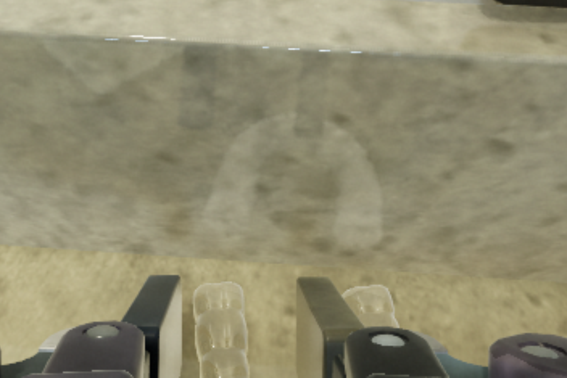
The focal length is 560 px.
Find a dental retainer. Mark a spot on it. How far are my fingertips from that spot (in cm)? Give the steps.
Where the fingertips would meet: at (240, 322), depth ≈ 12.3 cm
Dental retainer: at (215, 311), depth ≈ 14.1 cm
Forward = object depth - fingertip depth = 14.1 - 12.3 = 1.8 cm
Right of the fingertips ≈ -0.6 cm
Down from the fingertips ≈ 0.3 cm
Distance = sqrt(forward^2 + right^2 + down^2) = sqrt(1.8^2 + (-0.6)^2 + 0.3^2) = 1.9 cm
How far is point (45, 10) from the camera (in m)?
0.11
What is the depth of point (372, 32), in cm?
10.6
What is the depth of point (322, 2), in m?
0.11
